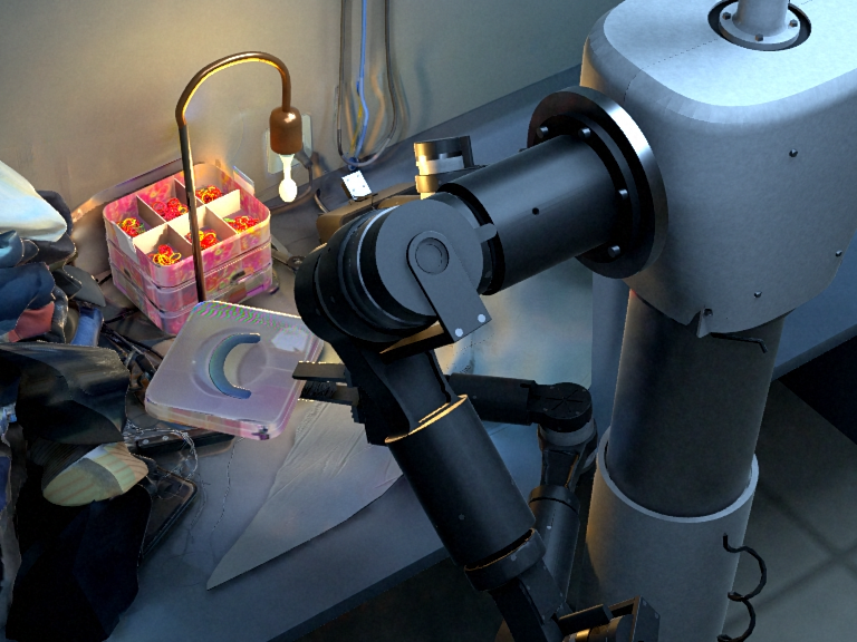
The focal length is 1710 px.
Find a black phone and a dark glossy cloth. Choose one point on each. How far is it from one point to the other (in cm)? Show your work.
Black phone: pixel (164, 517), depth: about 193.9 cm
Dark glossy cloth: pixel (49, 405), depth: about 181.8 cm
Offset across the image: about 16.9 cm
Depth offset = 193.9 - 181.8 = 12.1 cm
Distance = sqrt(offset across the image^2 + depth offset^2) = sqrt(16.9^2 + 12.1^2) = 20.8 cm
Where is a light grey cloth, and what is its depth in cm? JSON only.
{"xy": [304, 504], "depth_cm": 196.3}
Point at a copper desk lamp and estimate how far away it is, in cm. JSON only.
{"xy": [288, 132], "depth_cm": 197.7}
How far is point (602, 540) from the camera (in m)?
1.93
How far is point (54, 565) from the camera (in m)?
1.81
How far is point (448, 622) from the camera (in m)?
2.77
